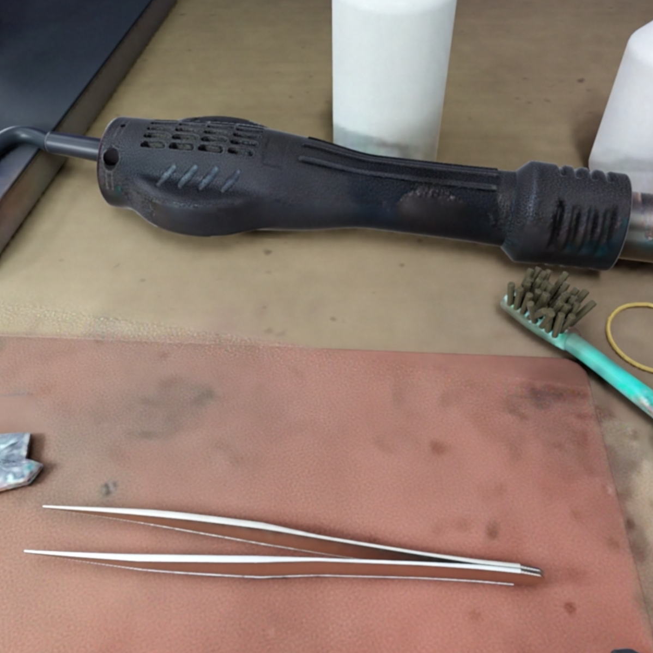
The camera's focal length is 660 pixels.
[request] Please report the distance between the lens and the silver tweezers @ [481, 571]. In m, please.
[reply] 0.150 meters
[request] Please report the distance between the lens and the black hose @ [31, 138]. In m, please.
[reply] 0.249 meters
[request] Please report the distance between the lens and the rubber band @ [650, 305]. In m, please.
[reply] 0.216 meters
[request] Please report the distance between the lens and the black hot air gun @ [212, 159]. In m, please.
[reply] 0.219 meters
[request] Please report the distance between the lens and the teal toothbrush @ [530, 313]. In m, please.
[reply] 0.199 meters
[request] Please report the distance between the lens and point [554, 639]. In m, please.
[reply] 0.147 meters
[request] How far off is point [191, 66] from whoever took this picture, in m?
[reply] 0.326 meters
